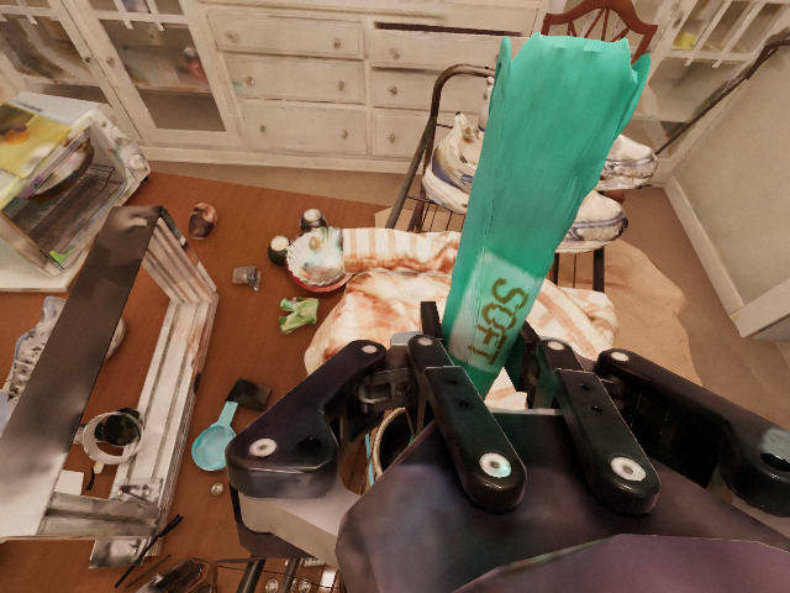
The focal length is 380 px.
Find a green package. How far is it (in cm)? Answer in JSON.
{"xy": [532, 98], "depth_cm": 8.1}
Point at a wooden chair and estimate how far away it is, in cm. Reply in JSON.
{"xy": [625, 6], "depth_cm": 141.2}
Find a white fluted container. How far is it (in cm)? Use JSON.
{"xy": [324, 260], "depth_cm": 86.5}
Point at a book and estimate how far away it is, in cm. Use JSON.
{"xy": [26, 153], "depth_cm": 74.1}
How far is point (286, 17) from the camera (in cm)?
156.3
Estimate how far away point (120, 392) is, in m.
0.711
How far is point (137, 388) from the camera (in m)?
0.716
